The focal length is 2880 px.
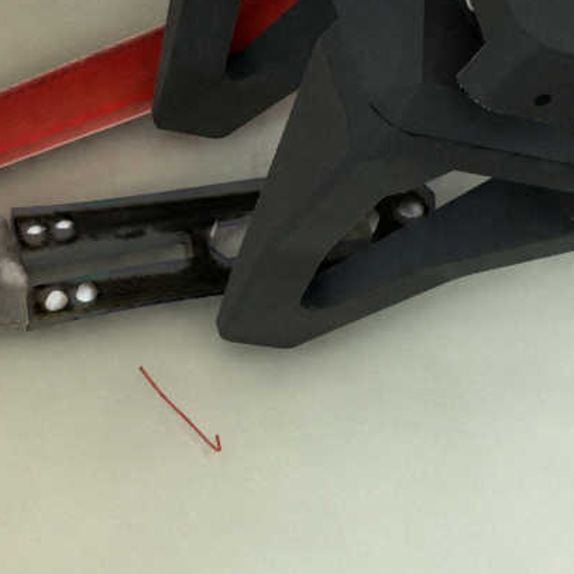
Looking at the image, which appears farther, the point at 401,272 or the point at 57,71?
the point at 57,71

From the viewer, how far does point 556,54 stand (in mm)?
366

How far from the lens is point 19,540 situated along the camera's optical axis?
43.4cm

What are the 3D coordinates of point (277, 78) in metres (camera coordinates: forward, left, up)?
(0.475, 0.002, 0.034)

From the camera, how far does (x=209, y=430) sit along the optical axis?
0.45 meters

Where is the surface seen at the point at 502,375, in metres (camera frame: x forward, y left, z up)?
(0.469, -0.035, -0.014)

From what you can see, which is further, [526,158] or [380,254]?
[380,254]

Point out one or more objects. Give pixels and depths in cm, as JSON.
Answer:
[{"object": "red seam ripper", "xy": [100, 98], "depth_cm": 47.5}, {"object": "small black thread snips", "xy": [86, 230], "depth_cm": 46.4}]

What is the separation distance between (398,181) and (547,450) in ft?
0.26

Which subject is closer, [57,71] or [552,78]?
[552,78]

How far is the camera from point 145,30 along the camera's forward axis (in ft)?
1.64

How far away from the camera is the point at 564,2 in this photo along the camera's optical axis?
0.37 m

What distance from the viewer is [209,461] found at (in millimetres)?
448

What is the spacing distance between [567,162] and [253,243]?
55mm

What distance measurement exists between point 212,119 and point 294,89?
15mm

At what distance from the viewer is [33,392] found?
0.45 meters

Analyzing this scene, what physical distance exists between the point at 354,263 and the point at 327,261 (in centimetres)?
2.1

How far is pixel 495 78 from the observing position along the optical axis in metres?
0.37
